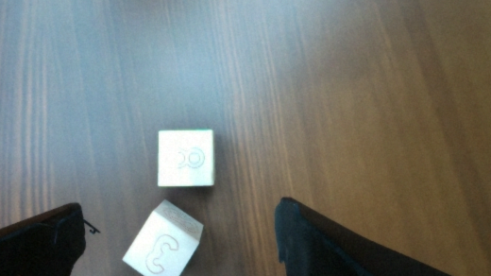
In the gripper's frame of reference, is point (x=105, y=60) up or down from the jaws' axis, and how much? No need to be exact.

up 0.05 meters

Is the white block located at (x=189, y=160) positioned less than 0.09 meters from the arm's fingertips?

yep

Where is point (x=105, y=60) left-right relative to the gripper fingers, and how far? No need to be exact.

left 0.07 meters

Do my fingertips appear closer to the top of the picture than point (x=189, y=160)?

nope

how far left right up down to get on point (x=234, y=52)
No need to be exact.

right 0.03 meters, up 0.05 meters

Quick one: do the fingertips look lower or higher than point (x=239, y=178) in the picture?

lower

